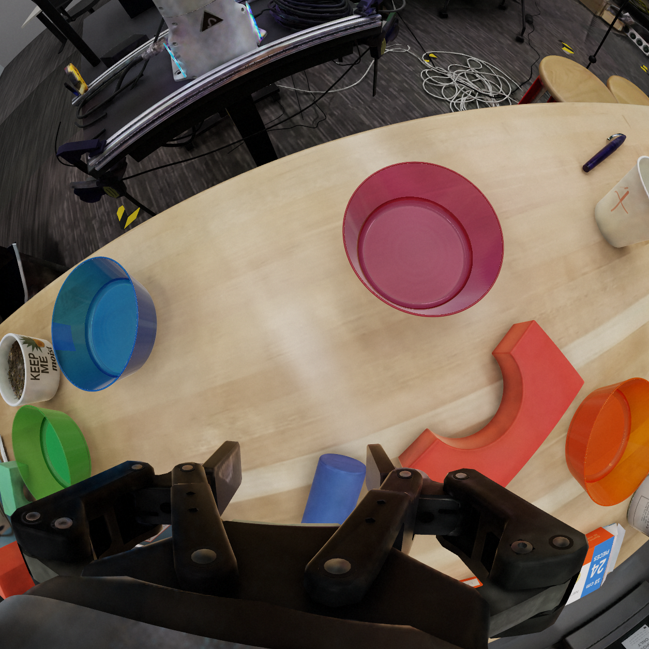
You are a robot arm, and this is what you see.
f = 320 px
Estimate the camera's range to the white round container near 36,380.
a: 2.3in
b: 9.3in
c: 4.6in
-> b
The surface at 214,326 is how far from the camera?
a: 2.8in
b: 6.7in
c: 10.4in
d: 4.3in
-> c
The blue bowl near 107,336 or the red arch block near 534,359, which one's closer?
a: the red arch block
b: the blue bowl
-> a
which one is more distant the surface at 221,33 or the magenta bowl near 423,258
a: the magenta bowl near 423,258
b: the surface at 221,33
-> b
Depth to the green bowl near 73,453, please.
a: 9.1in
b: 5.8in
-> a
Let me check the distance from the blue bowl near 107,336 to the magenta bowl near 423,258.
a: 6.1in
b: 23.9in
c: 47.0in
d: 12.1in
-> d
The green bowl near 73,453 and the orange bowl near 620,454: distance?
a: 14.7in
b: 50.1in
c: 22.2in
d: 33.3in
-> c
